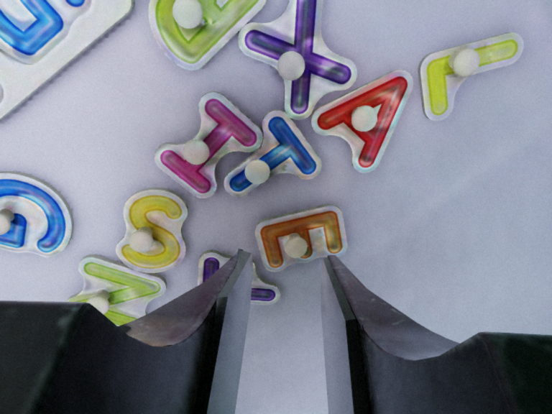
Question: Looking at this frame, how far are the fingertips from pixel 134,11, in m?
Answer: 0.111 m

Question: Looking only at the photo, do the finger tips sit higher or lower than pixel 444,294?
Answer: Higher

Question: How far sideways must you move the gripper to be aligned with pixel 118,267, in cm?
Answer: Left by 8.4 cm

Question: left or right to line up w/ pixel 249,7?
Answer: Left

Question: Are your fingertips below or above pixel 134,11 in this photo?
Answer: Below

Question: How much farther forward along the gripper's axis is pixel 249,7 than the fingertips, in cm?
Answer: 8.1 cm

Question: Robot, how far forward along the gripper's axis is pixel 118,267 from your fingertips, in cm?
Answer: 2.6 cm

